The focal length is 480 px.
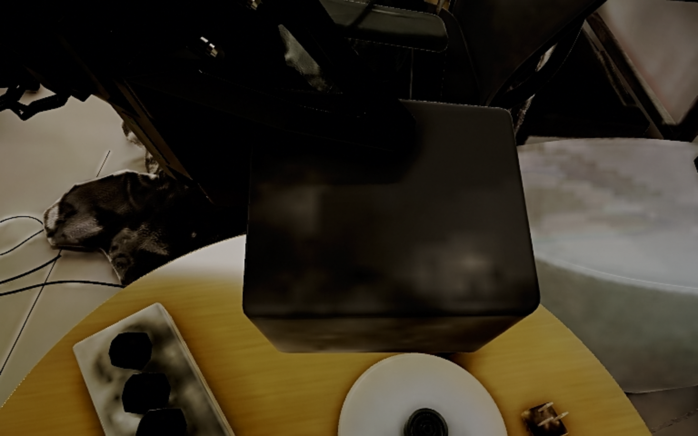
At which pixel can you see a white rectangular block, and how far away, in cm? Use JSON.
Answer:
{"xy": [124, 370], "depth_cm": 41.3}

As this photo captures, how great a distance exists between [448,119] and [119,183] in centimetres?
144.8

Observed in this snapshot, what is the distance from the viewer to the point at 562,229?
1.039 meters

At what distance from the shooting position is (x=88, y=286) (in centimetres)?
125.7

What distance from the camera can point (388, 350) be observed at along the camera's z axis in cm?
16.2

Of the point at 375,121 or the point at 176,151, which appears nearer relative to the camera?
the point at 375,121

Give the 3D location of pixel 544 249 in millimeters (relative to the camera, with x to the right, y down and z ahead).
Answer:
(417, 67, 1026)

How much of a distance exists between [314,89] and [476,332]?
0.400 feet

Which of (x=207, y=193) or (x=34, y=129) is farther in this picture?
(x=34, y=129)

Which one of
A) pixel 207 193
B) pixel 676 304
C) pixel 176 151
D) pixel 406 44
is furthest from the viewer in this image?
pixel 676 304

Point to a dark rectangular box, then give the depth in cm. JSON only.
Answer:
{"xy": [469, 252], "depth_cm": 13.7}

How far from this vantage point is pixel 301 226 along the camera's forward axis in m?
0.140

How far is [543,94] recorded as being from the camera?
129.9cm

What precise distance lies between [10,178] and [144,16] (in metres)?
1.645

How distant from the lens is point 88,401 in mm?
425

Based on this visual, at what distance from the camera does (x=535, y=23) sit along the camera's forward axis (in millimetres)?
891

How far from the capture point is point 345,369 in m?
0.457

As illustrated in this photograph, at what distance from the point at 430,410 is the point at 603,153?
94.4 centimetres

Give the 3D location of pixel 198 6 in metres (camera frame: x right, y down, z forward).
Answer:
(-0.044, -0.062, 0.142)
